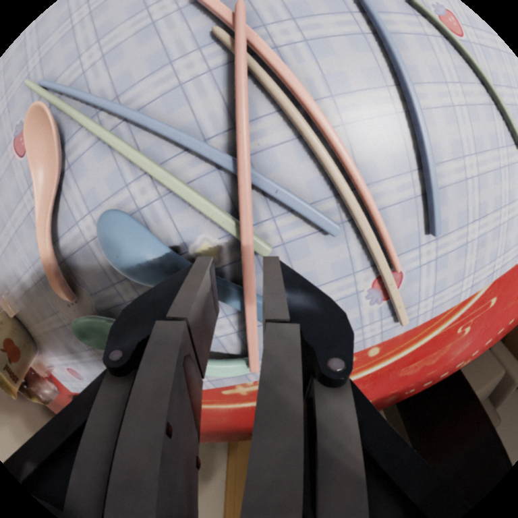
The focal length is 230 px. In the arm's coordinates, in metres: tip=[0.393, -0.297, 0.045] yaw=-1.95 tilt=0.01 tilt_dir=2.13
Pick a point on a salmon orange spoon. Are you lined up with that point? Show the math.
Salmon orange spoon: at (46, 136)
Spot straight below the gripper: (242, 259)
Gap right in the picture ≈ -0.127 m
Gap up in the picture ≈ 0.085 m
Picture right, in the arm's axes = (cos(yaw), sin(yaw)) = (cos(-1.95), sin(-1.95)) = (-0.370, -0.929)
Picture up, in the arm's axes = (-sin(yaw), cos(yaw)) = (0.929, -0.370)
Move = gap right · picture right + gap up · picture up = -0.127 · (-0.370, -0.929) + 0.085 · (0.929, -0.370) = (0.126, 0.087) m
Target = tip + move = (0.393, -0.297) + (0.126, 0.087) = (0.519, -0.210) m
Length of the move = √(0.126² + 0.087²) = 0.153 m
Lined up (within 0.02 m)? 0.153 ≥ 0.02, so no
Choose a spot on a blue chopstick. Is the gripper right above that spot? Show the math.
Blue chopstick: at (221, 158)
Spot straight below the gripper: (242, 259)
Gap right in the picture ≈ -0.009 m
Gap up in the picture ≈ 0.050 m
Picture right, in the arm's axes = (cos(yaw), sin(yaw)) = (cos(-1.95), sin(-1.95)) = (-0.370, -0.929)
Picture up, in the arm's axes = (-sin(yaw), cos(yaw)) = (0.929, -0.370)
Move = gap right · picture right + gap up · picture up = -0.009 · (-0.370, -0.929) + 0.050 · (0.929, -0.370) = (0.050, -0.010) m
Target = tip + move = (0.393, -0.297) + (0.050, -0.010) = (0.443, -0.307) m
Length of the move = √(0.050² + (-0.010)²) = 0.051 m
Lined up (within 0.02 m)? 0.051 ≥ 0.02, so no
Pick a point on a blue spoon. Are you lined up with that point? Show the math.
Blue spoon: at (144, 265)
Spot straight below the gripper: (242, 259)
Gap right in the picture ≈ -0.052 m
Gap up in the picture ≈ 0.001 m
Picture right, in the arm's axes = (cos(yaw), sin(yaw)) = (cos(-1.95), sin(-1.95)) = (-0.370, -0.929)
Picture up, in the arm's axes = (-sin(yaw), cos(yaw)) = (0.929, -0.370)
Move = gap right · picture right + gap up · picture up = -0.052 · (-0.370, -0.929) + 0.001 · (0.929, -0.370) = (0.020, 0.048) m
Target = tip + move = (0.393, -0.297) + (0.020, 0.048) = (0.413, -0.249) m
Length of the move = √(0.020² + 0.048²) = 0.052 m
Lined up (within 0.02 m)? 0.052 ≥ 0.02, so no
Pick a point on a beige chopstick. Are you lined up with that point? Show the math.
Beige chopstick: at (328, 161)
Spot straight below the gripper: (242, 259)
Gap right in the picture ≈ 0.041 m
Gap up in the picture ≈ 0.050 m
Picture right, in the arm's axes = (cos(yaw), sin(yaw)) = (cos(-1.95), sin(-1.95)) = (-0.370, -0.929)
Picture up, in the arm's axes = (-sin(yaw), cos(yaw)) = (0.929, -0.370)
Move = gap right · picture right + gap up · picture up = 0.041 · (-0.370, -0.929) + 0.050 · (0.929, -0.370) = (0.031, -0.057) m
Target = tip + move = (0.393, -0.297) + (0.031, -0.057) = (0.424, -0.354) m
Length of the move = √(0.031² + (-0.057)²) = 0.065 m
Lined up (within 0.02 m)? 0.065 ≥ 0.02, so no
